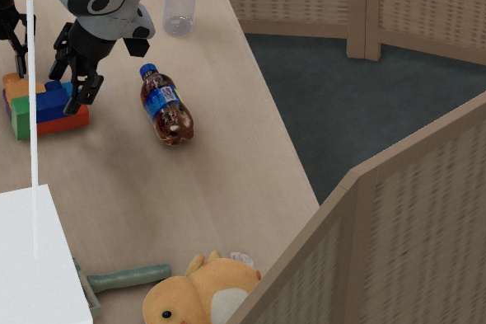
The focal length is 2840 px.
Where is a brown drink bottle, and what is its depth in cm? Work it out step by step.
Pixel: (165, 103)
Edges: (148, 116), (181, 98)
Apparent span = √((181 - 148)² + (116 - 98)²) = 38 px
Physical span ≈ 6.4 cm
Distance from the camera = focal length · physical span / apparent span = 2840 · 6.4 / 38 = 478.3 cm
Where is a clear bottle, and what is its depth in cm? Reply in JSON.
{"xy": [173, 11], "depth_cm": 479.9}
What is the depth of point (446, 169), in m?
3.527
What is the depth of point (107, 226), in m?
4.583
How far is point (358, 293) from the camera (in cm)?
358.2
